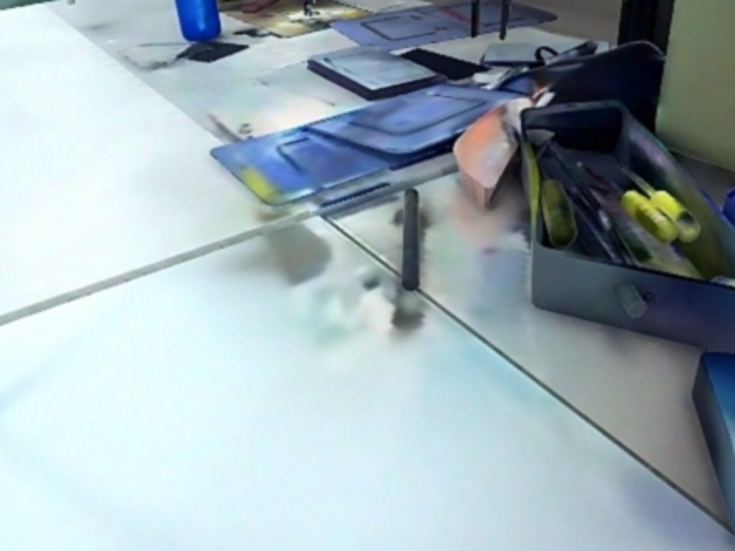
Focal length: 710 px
Depth of the surface at (57, 294) from the viewer? In m, please.
0.490 metres.
distance from camera to the surface at (241, 473)? In m, please.
0.345 metres.
What's farther from the viewpoint: the surface at (206, 346) or the blue templates seen at (407, 112)?
The blue templates seen at (407, 112).
closer one? the surface at (170, 243) / the surface at (180, 500)
The surface at (180, 500).
The surface at (601, 312) vs the surface at (25, 73): is the first one farther from the camera? Return a boolean.
False
How far is the surface at (241, 473) from the blue templates seen at (407, 112)? In m, please.
0.459 metres.
